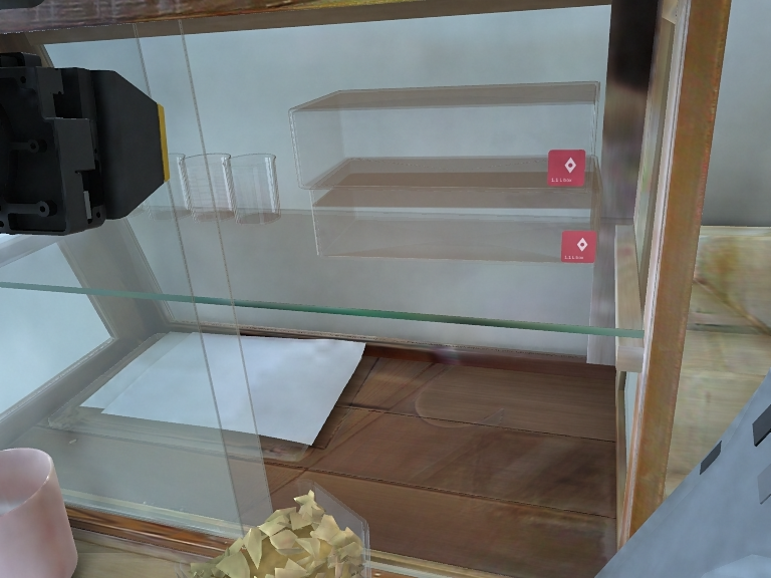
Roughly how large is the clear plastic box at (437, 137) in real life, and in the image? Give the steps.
Real size ~ 19.4 cm
Edge pixels: (290, 137), (596, 137)
Apparent size = 596 - 290 = 306 px
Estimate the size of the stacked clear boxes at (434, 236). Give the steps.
Real size ~ 19.3 cm
Edge pixels: (315, 236), (599, 237)
Apparent size = sqrt((599 - 315)**2 + (237 - 236)**2) = 284 px
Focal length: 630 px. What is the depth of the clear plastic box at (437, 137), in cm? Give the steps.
Depth = focal length * real size / apparent size = 630 * 19.4 / 306 = 39.9 cm
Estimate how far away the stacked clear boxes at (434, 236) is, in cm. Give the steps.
Depth = focal length * real size / apparent size = 630 * 19.3 / 284 = 42.8 cm
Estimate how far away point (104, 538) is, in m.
0.491
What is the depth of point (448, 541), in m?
0.452
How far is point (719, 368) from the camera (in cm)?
45.1
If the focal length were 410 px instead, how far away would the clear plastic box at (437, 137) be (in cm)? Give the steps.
Depth = focal length * real size / apparent size = 410 * 19.4 / 306 = 26.0 cm
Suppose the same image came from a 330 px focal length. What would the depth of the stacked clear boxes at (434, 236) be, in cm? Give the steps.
Depth = focal length * real size / apparent size = 330 * 19.3 / 284 = 22.4 cm
